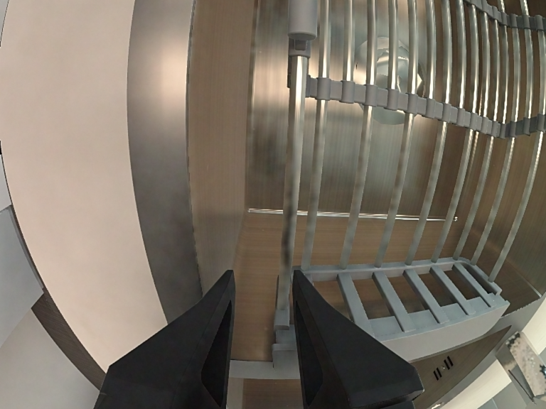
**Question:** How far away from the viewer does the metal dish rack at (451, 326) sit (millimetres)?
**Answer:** About 112 millimetres.

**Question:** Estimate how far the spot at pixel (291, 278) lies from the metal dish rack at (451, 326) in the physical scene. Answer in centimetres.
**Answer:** About 12.1 centimetres.

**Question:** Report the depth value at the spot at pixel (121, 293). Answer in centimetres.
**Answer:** About 10.2 centimetres.

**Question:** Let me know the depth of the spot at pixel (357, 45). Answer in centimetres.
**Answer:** About 23.0 centimetres.

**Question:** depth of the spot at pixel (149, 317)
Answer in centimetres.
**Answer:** About 10.9 centimetres.

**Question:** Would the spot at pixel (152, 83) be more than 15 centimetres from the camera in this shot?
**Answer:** No.

